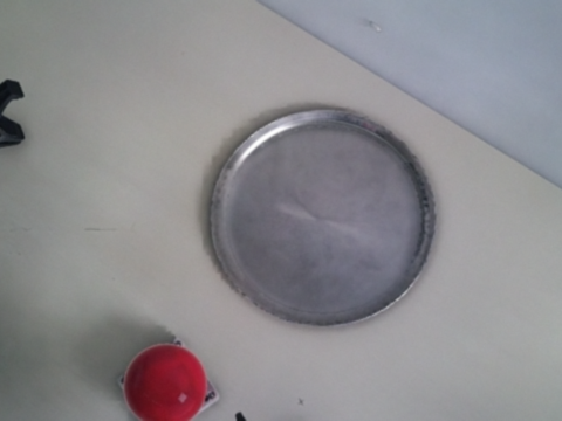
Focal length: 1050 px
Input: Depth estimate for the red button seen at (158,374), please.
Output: 1.11 metres.
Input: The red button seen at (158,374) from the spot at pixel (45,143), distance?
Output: 0.34 metres.
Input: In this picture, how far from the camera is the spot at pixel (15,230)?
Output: 1.24 metres.
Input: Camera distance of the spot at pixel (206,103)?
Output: 1.27 metres.
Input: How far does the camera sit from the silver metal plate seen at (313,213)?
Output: 1.23 metres.
